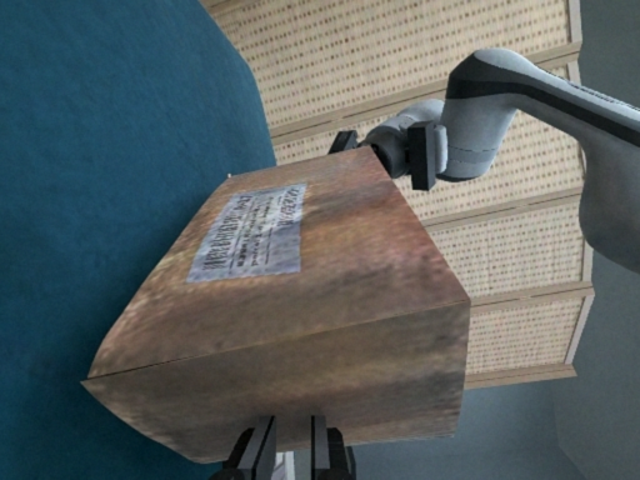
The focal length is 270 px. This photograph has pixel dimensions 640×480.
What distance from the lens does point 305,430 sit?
141 mm

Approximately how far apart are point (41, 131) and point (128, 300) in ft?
0.363

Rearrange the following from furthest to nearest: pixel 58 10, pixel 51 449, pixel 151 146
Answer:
pixel 151 146 → pixel 58 10 → pixel 51 449

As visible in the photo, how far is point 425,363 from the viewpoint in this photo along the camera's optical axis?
113mm

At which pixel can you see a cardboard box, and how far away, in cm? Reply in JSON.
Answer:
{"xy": [238, 314], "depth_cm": 11.6}

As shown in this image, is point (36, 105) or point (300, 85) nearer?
point (36, 105)

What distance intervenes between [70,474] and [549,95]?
500 mm

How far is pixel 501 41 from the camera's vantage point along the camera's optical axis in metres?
0.929

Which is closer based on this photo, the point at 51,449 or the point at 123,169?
the point at 51,449

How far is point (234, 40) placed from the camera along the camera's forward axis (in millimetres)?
1024

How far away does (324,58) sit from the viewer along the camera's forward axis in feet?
3.278

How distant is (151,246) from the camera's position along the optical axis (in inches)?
8.40

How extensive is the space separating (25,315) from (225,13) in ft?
4.162

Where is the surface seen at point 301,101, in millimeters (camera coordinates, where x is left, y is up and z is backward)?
(70, 535, -1035)

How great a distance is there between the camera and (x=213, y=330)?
11.2 cm

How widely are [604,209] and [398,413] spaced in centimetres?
33.3

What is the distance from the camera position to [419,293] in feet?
0.340

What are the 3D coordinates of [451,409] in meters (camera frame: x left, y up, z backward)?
(-0.068, -0.088, -0.138)
